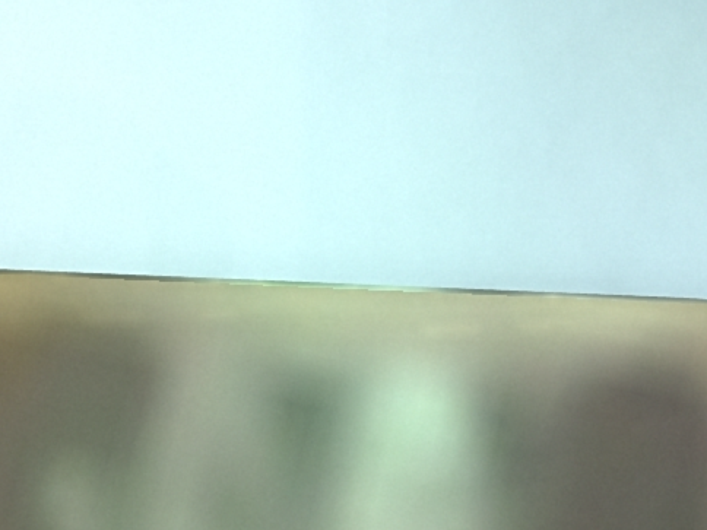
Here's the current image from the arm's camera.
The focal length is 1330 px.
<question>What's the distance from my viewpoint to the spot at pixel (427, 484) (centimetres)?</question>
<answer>Approx. 8.1 cm.</answer>
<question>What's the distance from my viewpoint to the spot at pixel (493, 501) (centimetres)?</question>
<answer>Approx. 8.1 cm.</answer>
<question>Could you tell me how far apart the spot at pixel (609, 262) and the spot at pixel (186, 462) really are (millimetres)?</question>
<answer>Approx. 78 mm.</answer>
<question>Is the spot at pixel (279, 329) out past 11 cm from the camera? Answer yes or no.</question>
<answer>No.</answer>
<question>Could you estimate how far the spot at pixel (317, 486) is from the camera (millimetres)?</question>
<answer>Approx. 81 mm.</answer>
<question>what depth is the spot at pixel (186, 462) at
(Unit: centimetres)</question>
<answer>Approx. 8.0 cm.</answer>
